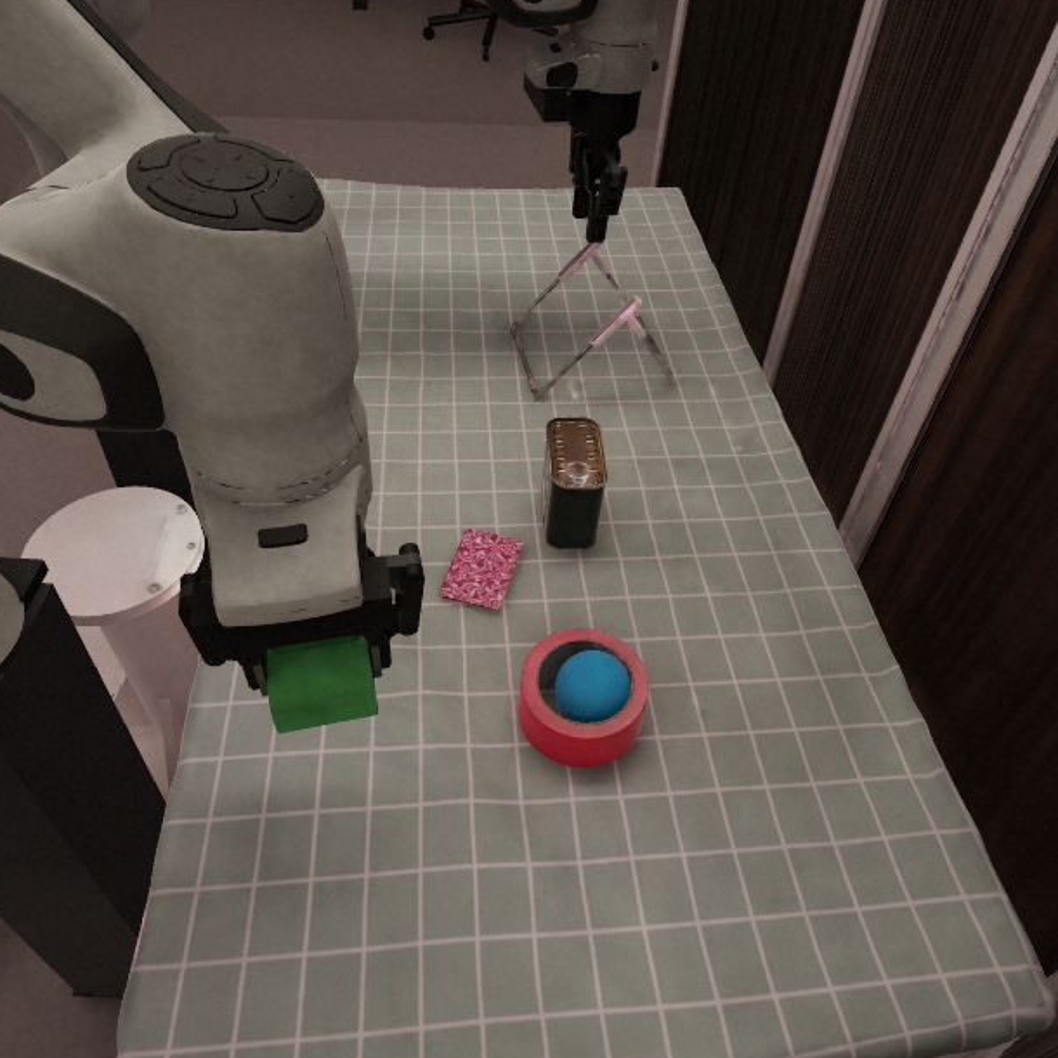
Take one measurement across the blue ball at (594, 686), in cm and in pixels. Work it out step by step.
Physical size ≈ 5.9 cm
Edge pixels: (555, 686), (630, 686)
Apparent size = 630 - 555 = 75 px
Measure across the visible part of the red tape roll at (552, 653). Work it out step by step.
Physical size ≈ 11.0 cm
Edge pixels: (569, 766), (595, 629)
Apparent size = √((595 - 569)² + (766 - 629)²) = 139 px
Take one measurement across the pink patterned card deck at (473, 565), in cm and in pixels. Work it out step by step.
Physical size ≈ 5.6 cm
Edge pixels: (454, 558), (509, 578)
Apparent size = √((509 - 454)² + (578 - 558)²) = 59 px
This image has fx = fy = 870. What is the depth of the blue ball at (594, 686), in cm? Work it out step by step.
Distance from the camera = focal length · physical size / apparent size = 870 · 5.9 / 75 = 68.4 cm
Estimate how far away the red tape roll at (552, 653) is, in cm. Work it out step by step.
Distance from the camera = focal length · physical size / apparent size = 870 · 11.0 / 139 = 68.8 cm
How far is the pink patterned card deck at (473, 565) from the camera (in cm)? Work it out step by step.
Distance from the camera = focal length · physical size / apparent size = 870 · 5.6 / 59 = 82.6 cm
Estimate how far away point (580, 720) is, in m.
0.674
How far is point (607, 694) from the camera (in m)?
0.666
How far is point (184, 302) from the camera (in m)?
0.324
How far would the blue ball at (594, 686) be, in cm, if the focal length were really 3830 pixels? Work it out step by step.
Distance from the camera = focal length · physical size / apparent size = 3830 · 5.9 / 75 = 301.3 cm
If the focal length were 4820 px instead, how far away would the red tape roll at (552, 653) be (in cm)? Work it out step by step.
Distance from the camera = focal length · physical size / apparent size = 4820 · 11.0 / 139 = 381.4 cm
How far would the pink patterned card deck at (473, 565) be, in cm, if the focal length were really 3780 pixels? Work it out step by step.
Distance from the camera = focal length · physical size / apparent size = 3780 · 5.6 / 59 = 358.8 cm
